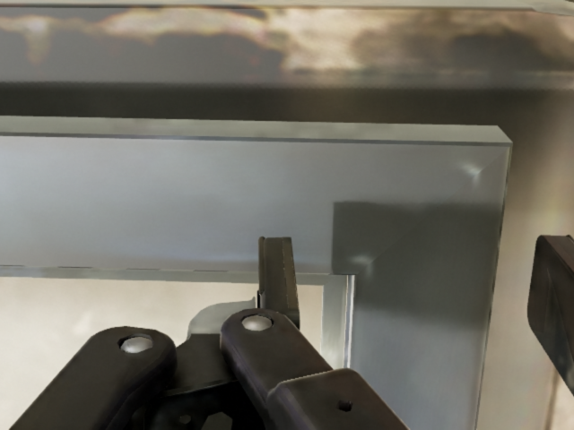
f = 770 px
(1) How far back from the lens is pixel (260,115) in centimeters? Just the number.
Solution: 26.5
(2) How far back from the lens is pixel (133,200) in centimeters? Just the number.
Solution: 19.0
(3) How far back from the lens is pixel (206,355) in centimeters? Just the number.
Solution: 12.3
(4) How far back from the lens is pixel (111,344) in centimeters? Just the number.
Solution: 11.4
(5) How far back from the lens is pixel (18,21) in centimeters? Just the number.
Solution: 25.2
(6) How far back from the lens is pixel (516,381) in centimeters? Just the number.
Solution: 30.6
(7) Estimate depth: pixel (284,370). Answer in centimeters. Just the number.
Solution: 10.8
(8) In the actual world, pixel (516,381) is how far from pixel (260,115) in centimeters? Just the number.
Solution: 14.8
